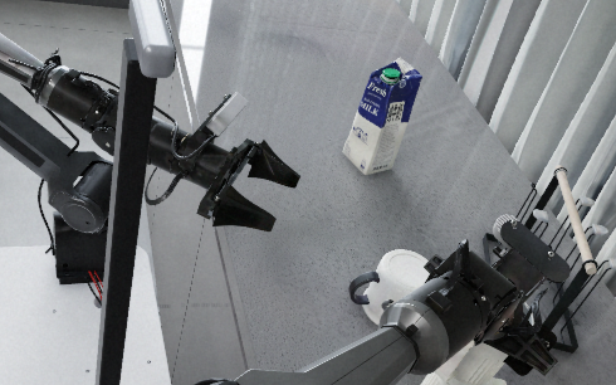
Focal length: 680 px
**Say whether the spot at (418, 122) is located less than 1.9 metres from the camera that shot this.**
Yes.

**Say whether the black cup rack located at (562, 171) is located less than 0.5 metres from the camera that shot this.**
No.

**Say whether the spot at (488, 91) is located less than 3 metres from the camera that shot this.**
Yes.

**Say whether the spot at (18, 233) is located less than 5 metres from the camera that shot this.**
Yes.

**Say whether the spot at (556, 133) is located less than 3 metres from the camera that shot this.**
Yes.

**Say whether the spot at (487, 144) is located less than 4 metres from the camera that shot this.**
Yes.

